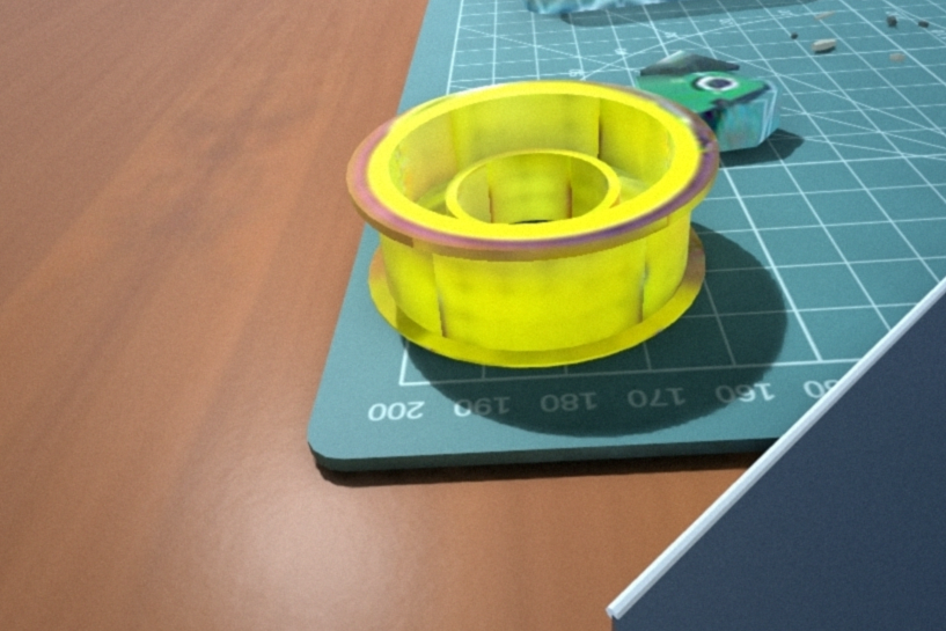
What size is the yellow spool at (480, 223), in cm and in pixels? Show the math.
True span ≈ 4.0 cm
Edge pixels: (367, 223), (690, 223)
Span in the image = 690 − 367 = 323 px
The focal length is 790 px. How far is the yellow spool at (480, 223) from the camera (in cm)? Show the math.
Depth = focal length × true span ÷ span in the image = 790 × 4.0 ÷ 323 = 9.8 cm
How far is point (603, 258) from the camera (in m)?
0.092
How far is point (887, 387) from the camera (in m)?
0.086
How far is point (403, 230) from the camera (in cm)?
9.2
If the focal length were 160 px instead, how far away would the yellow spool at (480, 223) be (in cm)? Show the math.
Depth = focal length × true span ÷ span in the image = 160 × 4.0 ÷ 323 = 2.0 cm
